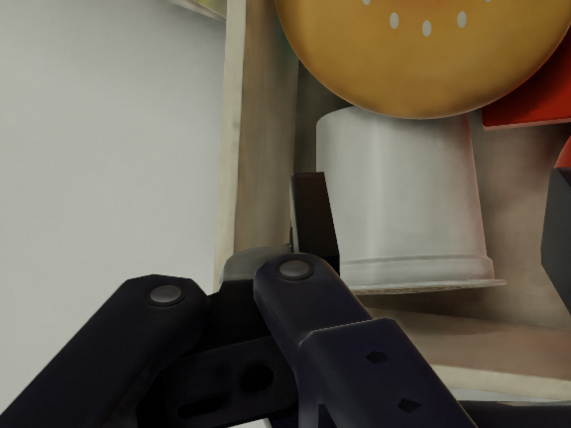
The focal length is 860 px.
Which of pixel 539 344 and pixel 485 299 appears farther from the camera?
pixel 485 299

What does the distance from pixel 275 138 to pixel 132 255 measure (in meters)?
0.068

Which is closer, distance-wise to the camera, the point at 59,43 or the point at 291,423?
the point at 291,423

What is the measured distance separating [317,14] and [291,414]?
0.325ft

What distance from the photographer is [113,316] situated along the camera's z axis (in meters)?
0.113

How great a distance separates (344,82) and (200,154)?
0.071m

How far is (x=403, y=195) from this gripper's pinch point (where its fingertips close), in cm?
2.6

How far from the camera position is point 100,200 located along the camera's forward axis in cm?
26.3

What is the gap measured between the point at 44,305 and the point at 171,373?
164 mm

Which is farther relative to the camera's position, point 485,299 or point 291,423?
point 485,299

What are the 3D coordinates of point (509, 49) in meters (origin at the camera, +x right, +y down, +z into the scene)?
(0.048, -0.035, 0.184)

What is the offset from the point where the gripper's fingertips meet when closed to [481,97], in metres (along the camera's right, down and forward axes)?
(0.014, -0.025, 0.018)

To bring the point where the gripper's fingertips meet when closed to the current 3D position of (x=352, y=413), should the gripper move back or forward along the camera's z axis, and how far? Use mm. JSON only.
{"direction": "back", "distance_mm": 83}

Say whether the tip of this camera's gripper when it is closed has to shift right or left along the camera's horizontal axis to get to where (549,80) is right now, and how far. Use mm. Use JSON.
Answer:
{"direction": "right", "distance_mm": 32}

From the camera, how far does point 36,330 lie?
27.0 cm

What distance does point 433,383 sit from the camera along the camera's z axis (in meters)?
0.092

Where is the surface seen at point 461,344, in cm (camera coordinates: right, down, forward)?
(4.1, 3.1, 20.2)

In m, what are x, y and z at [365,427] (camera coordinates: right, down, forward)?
(0.008, 0.022, 0.087)

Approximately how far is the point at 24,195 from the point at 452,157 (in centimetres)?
13.9

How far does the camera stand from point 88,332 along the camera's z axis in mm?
109

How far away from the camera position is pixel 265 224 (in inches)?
8.51

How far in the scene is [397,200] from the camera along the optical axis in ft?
0.649

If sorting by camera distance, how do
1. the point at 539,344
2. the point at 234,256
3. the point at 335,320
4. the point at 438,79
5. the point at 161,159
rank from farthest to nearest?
the point at 161,159, the point at 539,344, the point at 438,79, the point at 234,256, the point at 335,320

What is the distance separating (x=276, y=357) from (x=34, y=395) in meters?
0.037

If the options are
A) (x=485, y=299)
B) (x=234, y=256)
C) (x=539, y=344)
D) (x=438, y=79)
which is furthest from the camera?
(x=485, y=299)

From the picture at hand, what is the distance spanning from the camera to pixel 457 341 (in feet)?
0.674

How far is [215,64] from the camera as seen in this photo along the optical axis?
0.826ft
